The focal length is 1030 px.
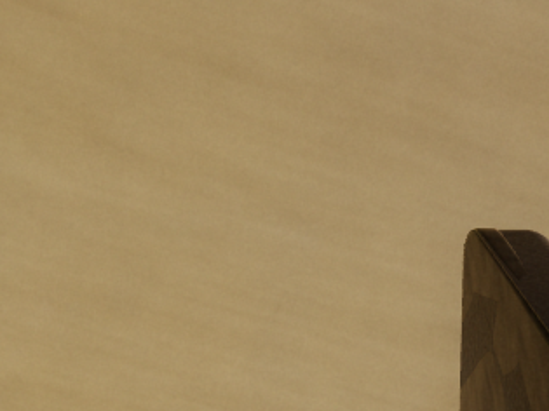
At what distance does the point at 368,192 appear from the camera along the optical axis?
0.143m

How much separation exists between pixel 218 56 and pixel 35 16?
24mm

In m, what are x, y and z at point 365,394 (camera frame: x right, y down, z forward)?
(0.013, 0.028, 0.155)

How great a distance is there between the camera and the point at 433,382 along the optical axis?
0.509ft

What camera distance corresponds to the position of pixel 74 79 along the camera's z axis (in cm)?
13.3

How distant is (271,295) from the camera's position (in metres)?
0.147

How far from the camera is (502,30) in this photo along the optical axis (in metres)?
0.138

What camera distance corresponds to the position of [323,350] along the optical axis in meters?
0.151

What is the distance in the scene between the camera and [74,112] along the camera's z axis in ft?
0.441

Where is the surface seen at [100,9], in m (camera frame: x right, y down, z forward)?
(-0.022, -0.025, 0.130)

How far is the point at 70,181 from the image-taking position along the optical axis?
0.138m

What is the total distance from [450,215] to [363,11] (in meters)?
0.031

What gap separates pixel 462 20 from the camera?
0.447ft

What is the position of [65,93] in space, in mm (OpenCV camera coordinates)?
(-28, -15, 133)
